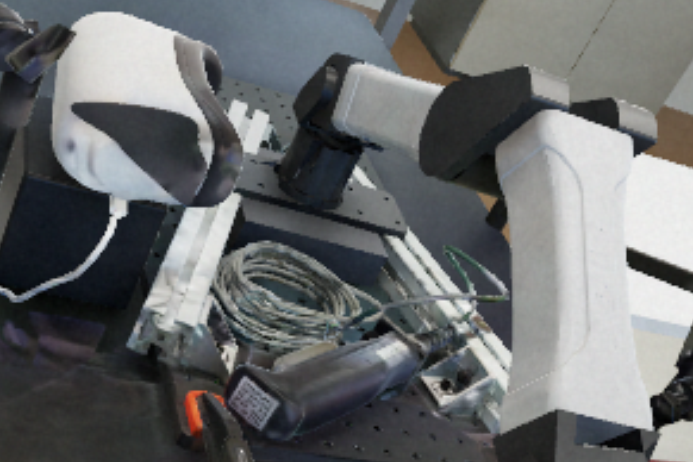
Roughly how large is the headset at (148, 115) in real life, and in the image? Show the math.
Physical span ~ 11.6 cm
Opposite edges: (52, 115), (228, 115)
Apparent span = 228 - 52 = 176 px
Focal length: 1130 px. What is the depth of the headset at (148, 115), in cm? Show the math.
Depth = focal length * physical span / apparent span = 1130 * 11.6 / 176 = 74.5 cm
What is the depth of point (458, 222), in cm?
125.7
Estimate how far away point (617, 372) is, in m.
0.578
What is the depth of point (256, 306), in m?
0.890
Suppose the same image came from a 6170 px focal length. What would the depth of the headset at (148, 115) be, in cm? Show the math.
Depth = focal length * physical span / apparent span = 6170 * 11.6 / 176 = 406.7 cm
